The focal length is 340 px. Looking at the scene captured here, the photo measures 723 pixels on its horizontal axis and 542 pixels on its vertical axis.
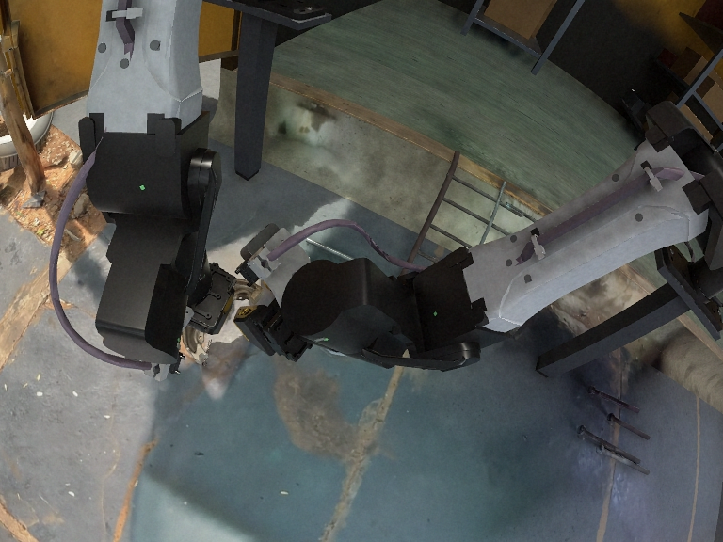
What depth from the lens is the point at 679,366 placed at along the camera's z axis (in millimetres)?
824

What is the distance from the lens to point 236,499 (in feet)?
1.324

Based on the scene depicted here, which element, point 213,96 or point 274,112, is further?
point 213,96

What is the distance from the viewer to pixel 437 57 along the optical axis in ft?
3.351

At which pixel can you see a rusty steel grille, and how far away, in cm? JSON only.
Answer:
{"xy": [410, 258], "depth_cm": 65.5}

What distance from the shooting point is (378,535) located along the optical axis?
0.426 metres

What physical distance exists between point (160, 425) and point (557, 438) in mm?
766

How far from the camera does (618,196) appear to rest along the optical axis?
6.21 inches

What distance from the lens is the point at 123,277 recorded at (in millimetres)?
176

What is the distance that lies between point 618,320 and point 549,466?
33.5 centimetres

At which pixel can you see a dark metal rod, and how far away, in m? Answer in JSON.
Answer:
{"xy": [616, 450], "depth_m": 0.592}

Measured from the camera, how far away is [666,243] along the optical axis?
16.1cm

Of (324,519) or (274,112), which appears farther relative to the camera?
(274,112)

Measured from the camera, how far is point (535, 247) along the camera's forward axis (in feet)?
0.647

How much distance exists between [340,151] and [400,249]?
26.9 cm

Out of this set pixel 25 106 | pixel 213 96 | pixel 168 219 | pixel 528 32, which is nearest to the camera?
pixel 168 219

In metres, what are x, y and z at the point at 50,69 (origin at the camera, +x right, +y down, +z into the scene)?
(-0.578, -0.375, 0.358)

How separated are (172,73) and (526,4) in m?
1.962

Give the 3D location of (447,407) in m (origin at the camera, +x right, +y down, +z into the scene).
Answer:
(0.157, 0.249, 0.571)
